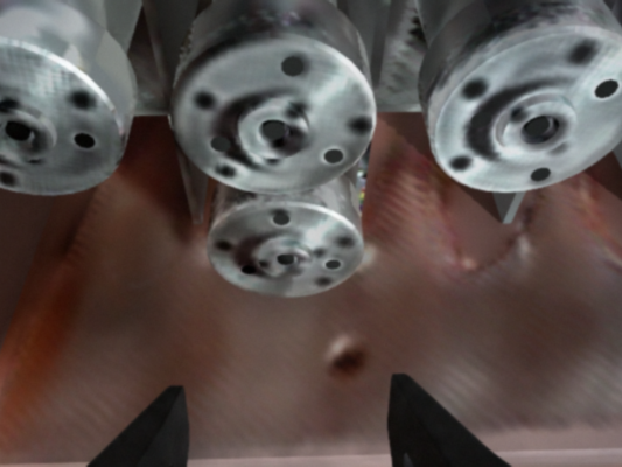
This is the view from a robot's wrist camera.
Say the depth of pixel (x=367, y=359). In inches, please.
About 5.6 inches.
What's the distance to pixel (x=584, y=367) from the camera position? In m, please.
0.143 meters.
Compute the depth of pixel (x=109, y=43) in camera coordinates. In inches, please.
Roughly 3.9 inches from the viewpoint.
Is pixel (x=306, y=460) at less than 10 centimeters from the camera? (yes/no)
No.
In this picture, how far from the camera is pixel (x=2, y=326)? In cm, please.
Depth: 14.3 centimeters.
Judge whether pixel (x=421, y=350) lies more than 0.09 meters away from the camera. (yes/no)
Yes.
